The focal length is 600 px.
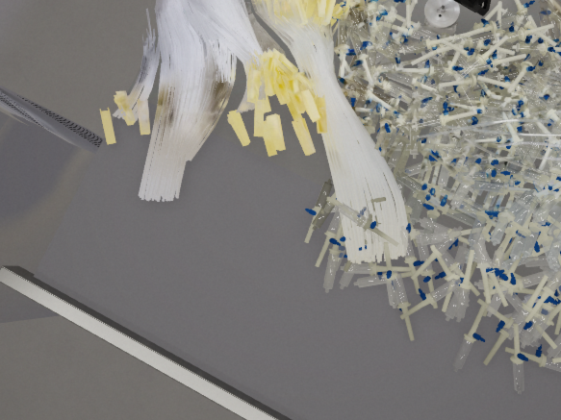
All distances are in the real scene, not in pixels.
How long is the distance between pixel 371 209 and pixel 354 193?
3.4 cm

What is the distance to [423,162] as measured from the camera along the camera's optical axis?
0.863 metres

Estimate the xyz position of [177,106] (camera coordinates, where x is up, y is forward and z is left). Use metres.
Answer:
(0.162, 0.940, 0.158)

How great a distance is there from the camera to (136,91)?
0.964 m

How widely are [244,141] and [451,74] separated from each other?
32.5 cm

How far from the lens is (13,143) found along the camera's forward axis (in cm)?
98.4

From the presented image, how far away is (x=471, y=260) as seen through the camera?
842mm

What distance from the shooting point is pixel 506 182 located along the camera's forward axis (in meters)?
0.859

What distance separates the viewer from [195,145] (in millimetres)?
931

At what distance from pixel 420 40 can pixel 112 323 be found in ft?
2.062

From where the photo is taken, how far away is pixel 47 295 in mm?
935

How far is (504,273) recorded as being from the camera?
33.69 inches

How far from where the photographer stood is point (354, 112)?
34.74 inches

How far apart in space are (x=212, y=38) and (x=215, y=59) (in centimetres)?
3.7

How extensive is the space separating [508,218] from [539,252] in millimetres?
64

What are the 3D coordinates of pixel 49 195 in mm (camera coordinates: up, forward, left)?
(30, 1163, 426)

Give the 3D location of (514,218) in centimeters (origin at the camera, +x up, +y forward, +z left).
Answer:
(-1.2, 84.6, -33.5)

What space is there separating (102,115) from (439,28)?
0.544 m
